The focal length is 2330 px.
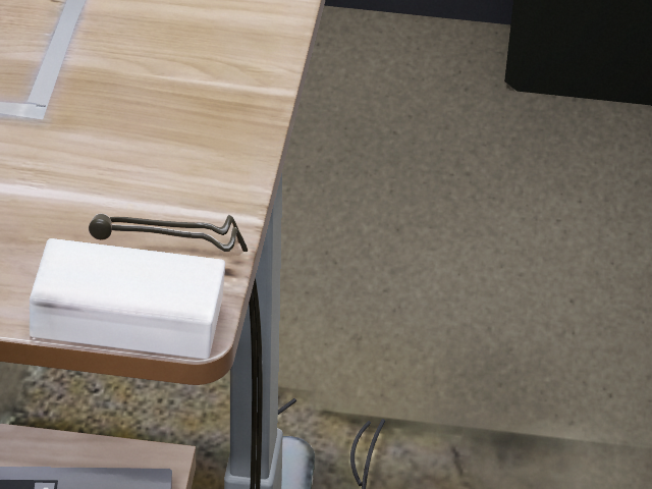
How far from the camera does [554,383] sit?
3.005 m

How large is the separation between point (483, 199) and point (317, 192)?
0.233m

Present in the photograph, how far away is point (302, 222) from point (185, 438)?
0.432 metres

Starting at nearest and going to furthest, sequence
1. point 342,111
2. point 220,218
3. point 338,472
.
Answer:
point 220,218 < point 338,472 < point 342,111

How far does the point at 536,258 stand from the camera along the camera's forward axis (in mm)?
3179

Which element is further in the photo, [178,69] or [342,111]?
[342,111]

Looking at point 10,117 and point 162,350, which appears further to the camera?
point 10,117

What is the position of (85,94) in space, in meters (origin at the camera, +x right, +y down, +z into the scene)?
(-0.210, -0.131, 2.029)

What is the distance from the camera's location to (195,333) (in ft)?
5.816

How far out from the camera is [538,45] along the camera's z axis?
133.21 inches

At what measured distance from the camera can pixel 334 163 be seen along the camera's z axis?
331.1 cm

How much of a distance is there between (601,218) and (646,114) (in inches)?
9.71

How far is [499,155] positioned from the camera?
10.948 feet

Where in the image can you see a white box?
[110,299]

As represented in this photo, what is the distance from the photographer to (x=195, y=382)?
180.7 centimetres

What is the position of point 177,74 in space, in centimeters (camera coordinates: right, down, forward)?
(-13.0, -14.9, 205.4)

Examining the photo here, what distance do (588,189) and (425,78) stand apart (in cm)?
32.8

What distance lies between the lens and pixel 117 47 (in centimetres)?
207.9
